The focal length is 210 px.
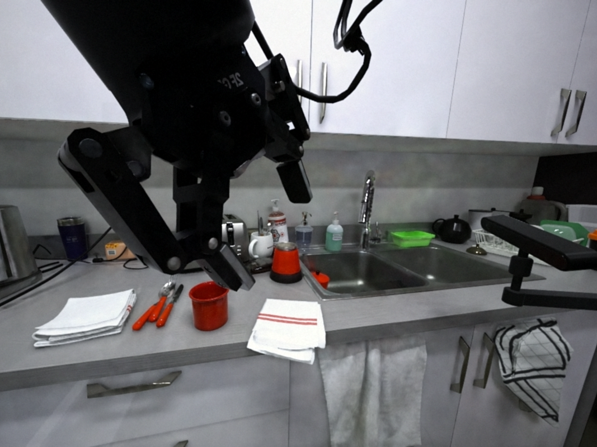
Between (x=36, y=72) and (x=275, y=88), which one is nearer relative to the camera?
(x=275, y=88)

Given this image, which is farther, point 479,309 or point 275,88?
point 479,309

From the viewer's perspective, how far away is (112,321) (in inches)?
16.08

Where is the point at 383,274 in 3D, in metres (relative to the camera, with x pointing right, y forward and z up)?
(0.355, 0.980, -0.223)

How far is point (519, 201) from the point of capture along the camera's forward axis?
1.56 meters

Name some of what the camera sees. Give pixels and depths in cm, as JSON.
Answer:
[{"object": "black teapot", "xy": [462, 232], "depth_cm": 124.2}, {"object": "checkered hanging towel", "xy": [534, 362], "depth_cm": 71.4}, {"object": "white towel", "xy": [285, 336], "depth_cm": 44.8}]

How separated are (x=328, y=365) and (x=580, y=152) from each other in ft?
5.99

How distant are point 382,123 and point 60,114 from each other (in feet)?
3.21

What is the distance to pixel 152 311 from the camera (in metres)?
0.48

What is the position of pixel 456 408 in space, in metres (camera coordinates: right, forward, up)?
(0.476, 0.719, -0.576)

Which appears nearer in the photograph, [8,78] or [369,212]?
[8,78]

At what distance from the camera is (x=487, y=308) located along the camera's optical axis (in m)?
0.63

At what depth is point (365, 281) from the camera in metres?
1.09

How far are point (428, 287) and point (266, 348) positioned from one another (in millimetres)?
561

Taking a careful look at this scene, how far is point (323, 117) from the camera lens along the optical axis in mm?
687

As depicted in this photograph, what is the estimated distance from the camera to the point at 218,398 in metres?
0.47

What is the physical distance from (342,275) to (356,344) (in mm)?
536

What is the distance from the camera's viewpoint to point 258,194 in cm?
103.6
